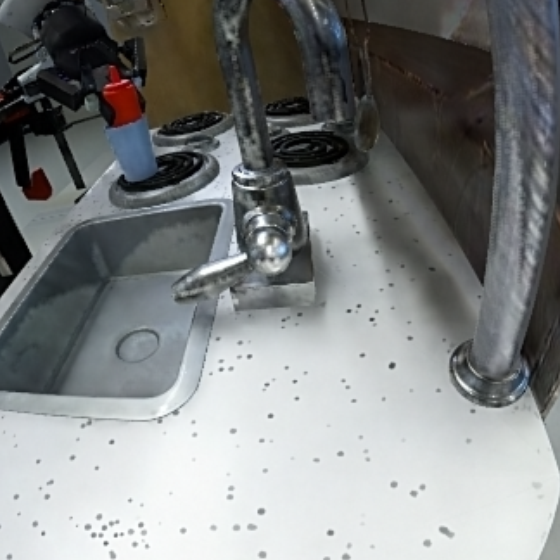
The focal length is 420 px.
Estimate how far from the lens the spot at pixel (116, 337) is. Report lengths in inches. Answer in a sentence.
The distance from the camera to the spot at pixel (116, 337) is 14.0 inches.
Can you estimate how far the tap spout @ (313, 12) is from the blue cup @ (140, 168)? Report lengths in inches. Answer in a sentence.
The 3D distance between the blue cup @ (140, 168) and the tap spout @ (313, 12) comes to 13.0 inches.
whats closer to the camera the sink basin @ (121, 330) or the tap spout @ (313, 12)
Answer in a sentence.
Of the two, the sink basin @ (121, 330) and the tap spout @ (313, 12), the one nearest the camera is the tap spout.
Please tell me the depth of the faucet handle @ (275, 241) as seen from the camera. Report lengths in inches. Answer in a sentence.
The depth of the faucet handle @ (275, 241) is 8.8 inches.
